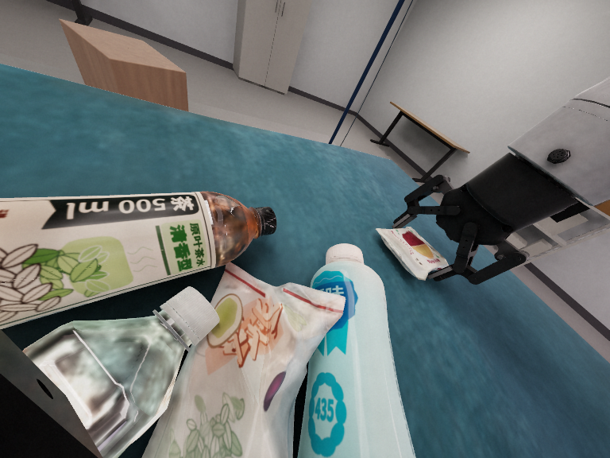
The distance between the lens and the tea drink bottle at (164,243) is 11.0 cm.
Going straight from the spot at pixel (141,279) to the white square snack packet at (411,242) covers 33.3 cm.
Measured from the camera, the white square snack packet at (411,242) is 29.3 cm away.
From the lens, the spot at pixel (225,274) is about 16.4 cm away.
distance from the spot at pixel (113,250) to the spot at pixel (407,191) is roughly 58.8 cm
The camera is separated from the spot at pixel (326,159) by 43.0 cm.
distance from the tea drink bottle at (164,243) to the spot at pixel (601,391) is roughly 63.3 cm
